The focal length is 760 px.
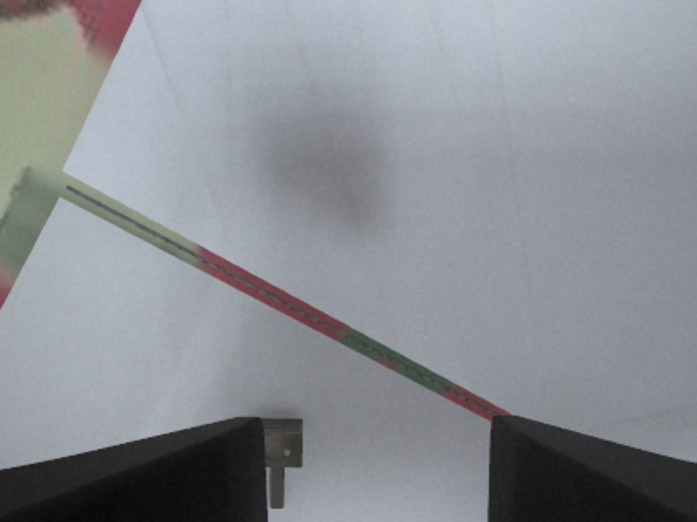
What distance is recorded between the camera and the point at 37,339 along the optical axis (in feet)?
0.404

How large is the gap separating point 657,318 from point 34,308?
0.097 metres

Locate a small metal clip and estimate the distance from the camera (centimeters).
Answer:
[285,441], 12.2 centimeters

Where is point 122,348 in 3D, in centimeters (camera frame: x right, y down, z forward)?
(-3.5, 1.4, 12.3)

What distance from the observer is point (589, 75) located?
0.360ft

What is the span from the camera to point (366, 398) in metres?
0.123

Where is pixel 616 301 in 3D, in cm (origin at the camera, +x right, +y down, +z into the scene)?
(4.2, 0.6, 11.8)

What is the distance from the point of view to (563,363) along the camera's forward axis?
0.121 m

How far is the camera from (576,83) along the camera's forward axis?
11.0 centimetres

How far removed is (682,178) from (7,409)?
0.111 m

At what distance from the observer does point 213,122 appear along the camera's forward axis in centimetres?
11.4

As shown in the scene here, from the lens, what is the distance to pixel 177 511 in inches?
2.02

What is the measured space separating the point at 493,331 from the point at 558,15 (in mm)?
49

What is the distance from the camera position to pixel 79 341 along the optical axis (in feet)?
0.403

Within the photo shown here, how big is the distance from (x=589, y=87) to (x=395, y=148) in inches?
1.19
